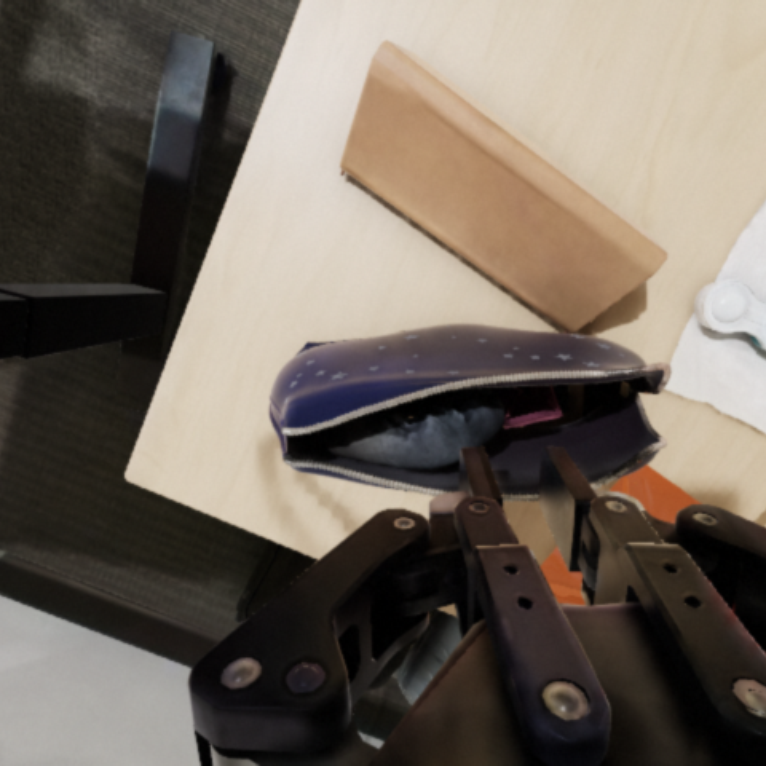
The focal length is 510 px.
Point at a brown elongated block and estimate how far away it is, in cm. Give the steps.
Position in the image: (436, 168)
Endpoints: (359, 100), (622, 297)
Apparent size = √((622 - 359)² + (297 - 100)²) = 329 px
Physical size ≈ 15.9 cm
Distance = focal length · physical size / apparent size = 510 · 15.9 / 329 = 24.6 cm
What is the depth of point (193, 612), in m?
1.192
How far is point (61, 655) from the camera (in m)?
1.006
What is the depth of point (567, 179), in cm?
23.3
